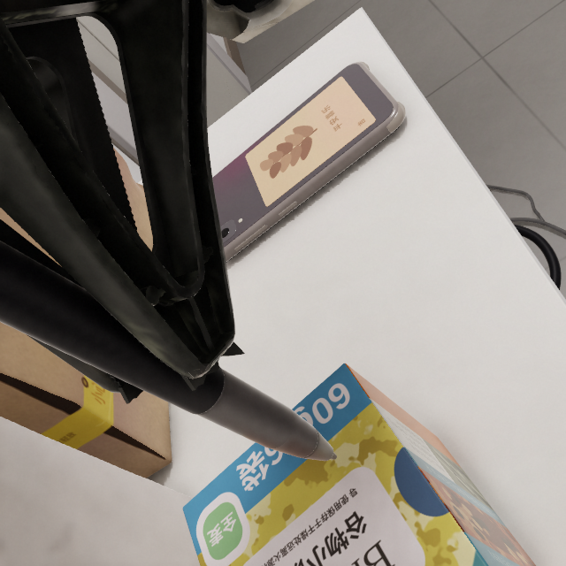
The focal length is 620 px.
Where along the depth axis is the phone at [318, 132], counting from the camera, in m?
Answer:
Depth: 0.384 meters.
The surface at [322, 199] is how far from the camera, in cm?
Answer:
Its depth is about 36.7 centimeters.
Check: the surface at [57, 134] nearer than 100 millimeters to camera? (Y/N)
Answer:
Y
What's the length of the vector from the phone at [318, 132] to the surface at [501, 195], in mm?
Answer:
Estimated: 898 millimeters.
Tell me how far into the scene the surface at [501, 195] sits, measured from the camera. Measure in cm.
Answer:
Estimated at 118.7 centimeters.
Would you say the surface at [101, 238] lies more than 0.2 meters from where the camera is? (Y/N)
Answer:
N
